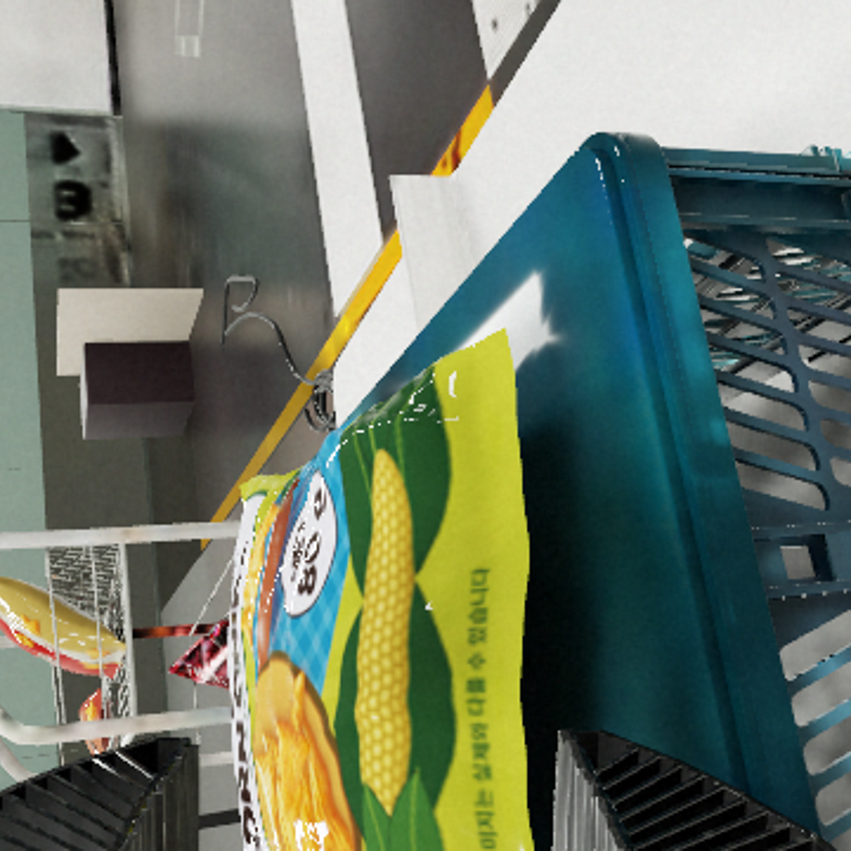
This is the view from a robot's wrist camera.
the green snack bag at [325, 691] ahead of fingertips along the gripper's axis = 70 millimetres
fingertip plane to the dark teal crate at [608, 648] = 50 millimetres
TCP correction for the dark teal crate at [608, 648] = right by 49 millimetres, up by 6 millimetres
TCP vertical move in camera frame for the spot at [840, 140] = up
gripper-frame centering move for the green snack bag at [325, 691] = left by 14 millimetres, down by 11 millimetres
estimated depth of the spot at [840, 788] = 397 millimetres
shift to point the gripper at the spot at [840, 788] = right by 173 millimetres, down by 105 millimetres
